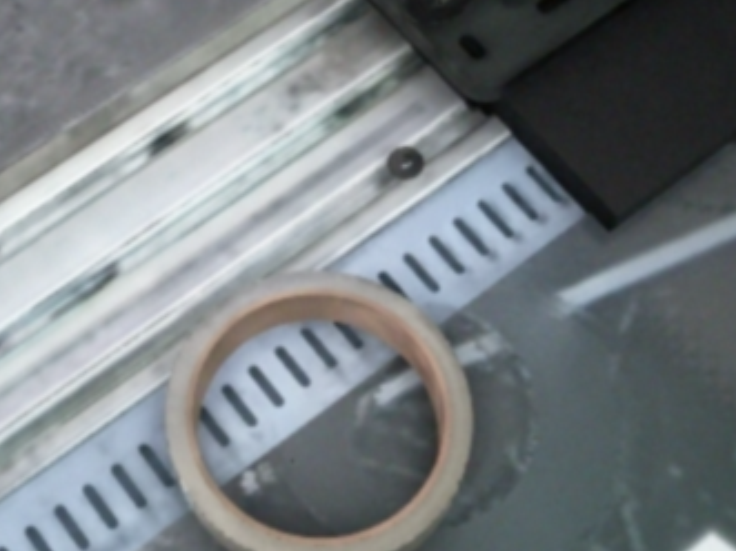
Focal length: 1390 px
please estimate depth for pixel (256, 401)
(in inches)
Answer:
around 17.7 in
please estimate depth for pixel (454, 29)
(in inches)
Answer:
around 19.0 in
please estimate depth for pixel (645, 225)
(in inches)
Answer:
around 18.9 in
